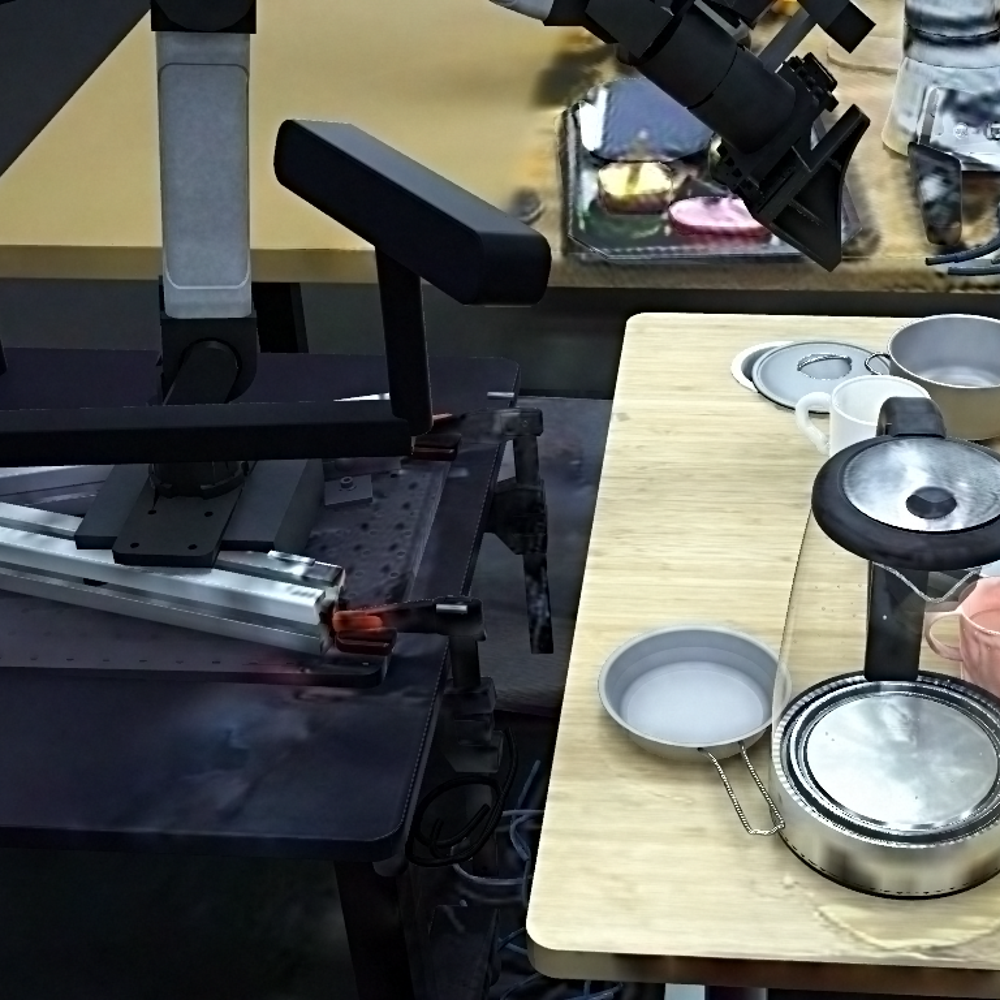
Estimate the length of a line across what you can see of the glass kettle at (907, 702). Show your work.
Real size ≈ 28.2 cm
Opposite edges: (891, 899), (933, 399)
Size in the image = √((933 - 891)² + (899 - 399)²) = 502 px
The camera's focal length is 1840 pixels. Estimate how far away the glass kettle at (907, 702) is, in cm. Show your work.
Distance = focal length · real size / size in the image = 1840 · 28.2 / 502 = 103.4 cm
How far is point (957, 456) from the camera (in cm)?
99.2
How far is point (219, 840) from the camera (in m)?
1.11
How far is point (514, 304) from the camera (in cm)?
70.9
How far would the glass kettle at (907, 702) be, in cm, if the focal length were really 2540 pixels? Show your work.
Distance = focal length · real size / size in the image = 2540 · 28.2 / 502 = 142.7 cm
